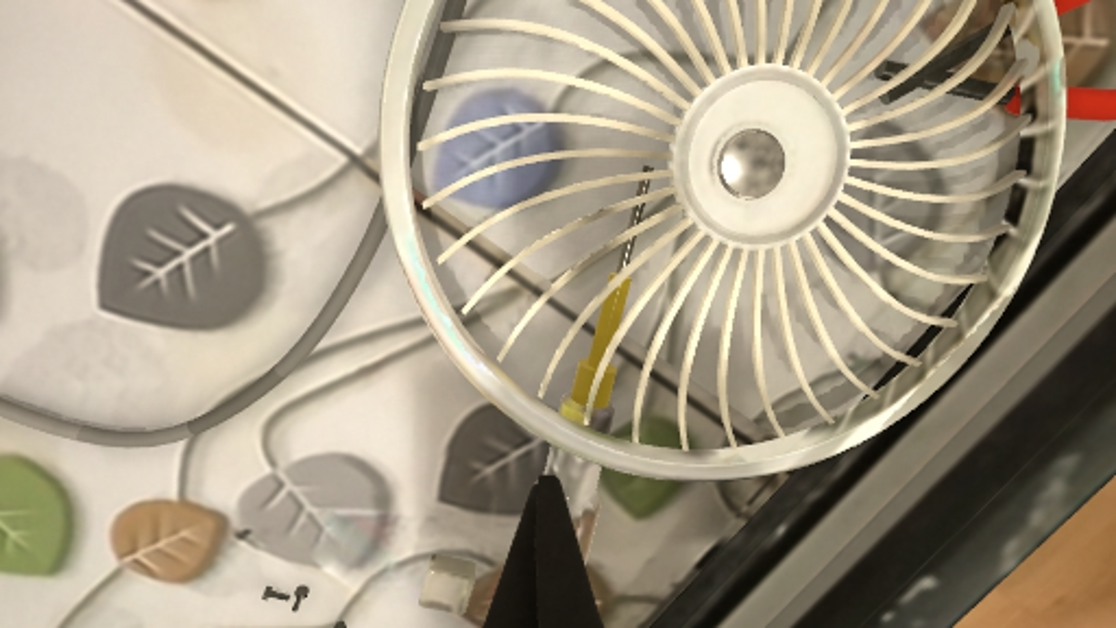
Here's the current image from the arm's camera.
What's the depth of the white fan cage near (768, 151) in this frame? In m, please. 0.172 metres
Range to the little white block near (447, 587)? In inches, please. 9.3 inches
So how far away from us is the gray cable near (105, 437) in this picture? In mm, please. 214 millimetres
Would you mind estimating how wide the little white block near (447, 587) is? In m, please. 0.017 metres
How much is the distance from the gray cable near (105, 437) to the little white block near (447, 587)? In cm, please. 12.2 centimetres
